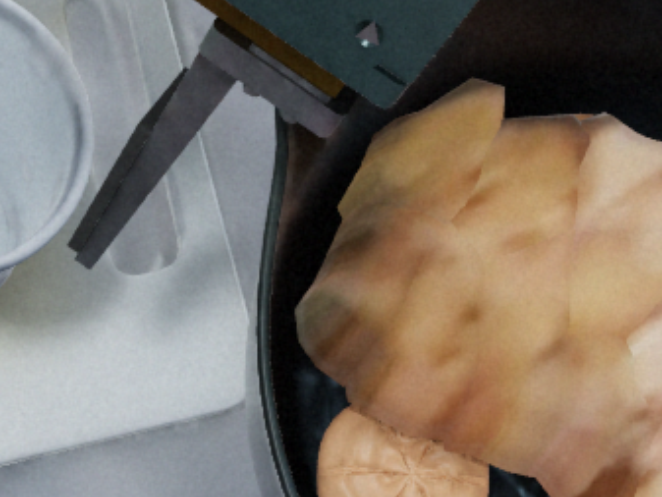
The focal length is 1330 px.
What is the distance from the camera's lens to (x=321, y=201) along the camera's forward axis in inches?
15.51

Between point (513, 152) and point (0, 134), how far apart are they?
0.457 feet

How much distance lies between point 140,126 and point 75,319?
139 mm

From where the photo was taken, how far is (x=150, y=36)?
40.5 centimetres

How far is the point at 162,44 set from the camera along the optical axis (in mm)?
405

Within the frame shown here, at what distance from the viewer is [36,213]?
0.34 m

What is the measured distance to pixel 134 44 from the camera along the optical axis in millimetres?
411

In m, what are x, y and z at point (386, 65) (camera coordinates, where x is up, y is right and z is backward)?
(0.028, 0.008, -0.214)

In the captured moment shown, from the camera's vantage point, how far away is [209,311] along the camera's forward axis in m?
0.39

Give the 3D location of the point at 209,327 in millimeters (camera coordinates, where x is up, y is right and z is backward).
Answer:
(-23, -36, -389)

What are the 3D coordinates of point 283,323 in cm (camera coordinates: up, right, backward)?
(-2.2, -1.4, -39.0)

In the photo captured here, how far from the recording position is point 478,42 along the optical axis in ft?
1.25

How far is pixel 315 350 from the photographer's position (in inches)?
14.24

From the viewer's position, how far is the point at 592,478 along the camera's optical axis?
0.36 meters
